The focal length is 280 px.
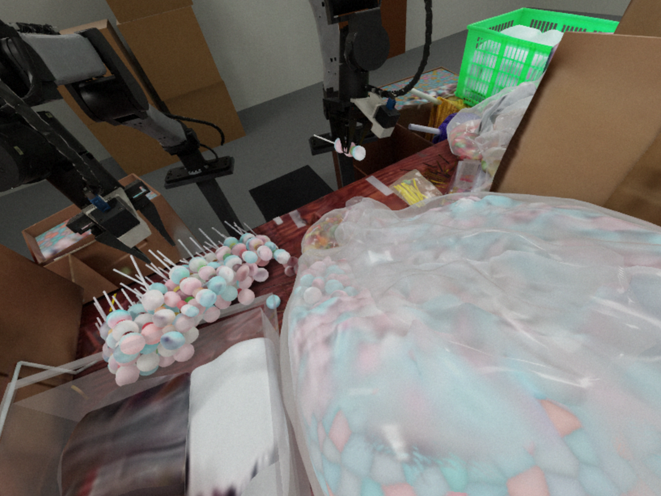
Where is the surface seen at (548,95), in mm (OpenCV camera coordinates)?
(298, -205, 370)

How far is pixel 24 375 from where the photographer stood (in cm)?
44.0

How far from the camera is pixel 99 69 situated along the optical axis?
48.5 centimetres

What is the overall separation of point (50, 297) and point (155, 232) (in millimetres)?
736

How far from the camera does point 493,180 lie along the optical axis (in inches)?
19.44

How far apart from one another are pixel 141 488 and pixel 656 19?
1138 mm

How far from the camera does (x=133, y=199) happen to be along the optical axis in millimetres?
412

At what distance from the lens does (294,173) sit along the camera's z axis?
1.30 meters

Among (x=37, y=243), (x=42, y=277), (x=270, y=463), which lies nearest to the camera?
(x=270, y=463)

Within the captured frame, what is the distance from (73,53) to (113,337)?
1.358ft

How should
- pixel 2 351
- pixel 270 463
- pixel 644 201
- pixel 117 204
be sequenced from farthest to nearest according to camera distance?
pixel 2 351
pixel 644 201
pixel 117 204
pixel 270 463

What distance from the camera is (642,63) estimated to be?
0.29m

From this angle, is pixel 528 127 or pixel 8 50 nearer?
pixel 8 50

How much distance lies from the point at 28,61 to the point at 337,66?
590 mm

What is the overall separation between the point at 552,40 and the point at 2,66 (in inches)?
66.91

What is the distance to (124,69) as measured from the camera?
1.740 feet

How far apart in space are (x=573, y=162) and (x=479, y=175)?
27.1cm

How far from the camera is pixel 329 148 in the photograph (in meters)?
0.87

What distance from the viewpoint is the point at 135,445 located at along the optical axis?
14.36 inches

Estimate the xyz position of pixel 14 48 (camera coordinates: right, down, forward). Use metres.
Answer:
(-0.311, -0.195, 0.304)

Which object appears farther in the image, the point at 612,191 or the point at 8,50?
the point at 612,191

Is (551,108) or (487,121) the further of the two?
(487,121)

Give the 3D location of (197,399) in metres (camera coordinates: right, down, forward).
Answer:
(-0.182, 0.211, 0.381)
